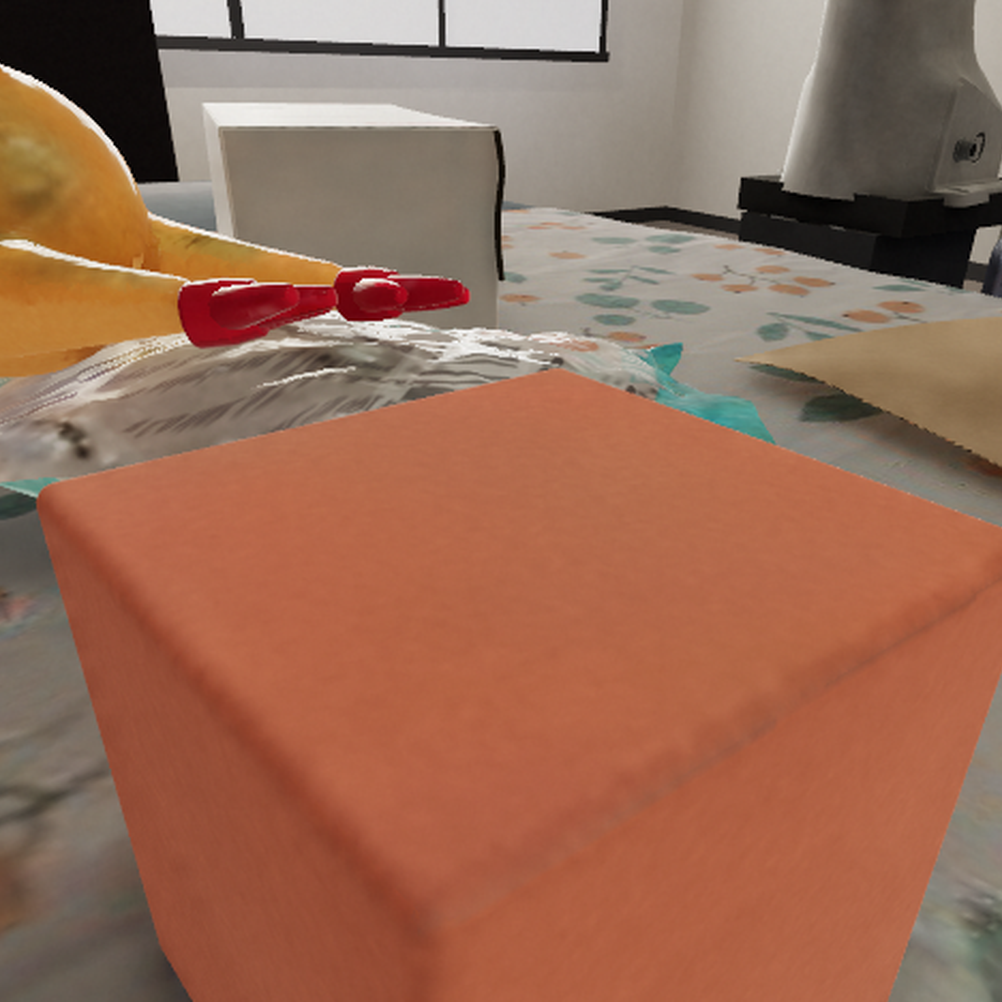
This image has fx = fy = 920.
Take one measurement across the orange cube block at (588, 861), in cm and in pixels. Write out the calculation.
Actual size ≈ 9.0 cm
Edge pixels: (178, 977), (974, 753)
Size in the image = √((974 - 178)² + (977 - 753)²) = 827 px
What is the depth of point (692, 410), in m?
0.21
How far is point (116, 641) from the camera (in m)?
0.08
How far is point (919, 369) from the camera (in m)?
0.34
